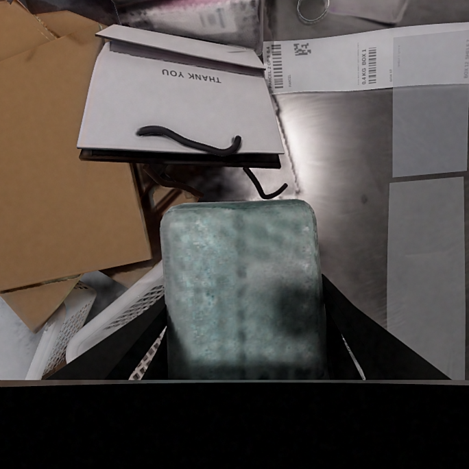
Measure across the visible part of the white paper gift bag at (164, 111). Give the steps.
Actual span ≈ 16.9 cm
Edges: (87, 97), (280, 133)
Span in the image = √((280 - 87)² + (133 - 97)²) = 196 px
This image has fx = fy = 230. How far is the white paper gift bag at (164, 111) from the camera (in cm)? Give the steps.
Depth = focal length · actual span / span in the image = 230 · 16.9 / 196 = 19.8 cm
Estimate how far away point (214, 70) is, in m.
0.255
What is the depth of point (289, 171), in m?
0.345
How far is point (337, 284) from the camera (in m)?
0.345
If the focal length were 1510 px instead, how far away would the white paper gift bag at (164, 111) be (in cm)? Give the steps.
Depth = focal length · actual span / span in the image = 1510 · 16.9 / 196 = 130.2 cm
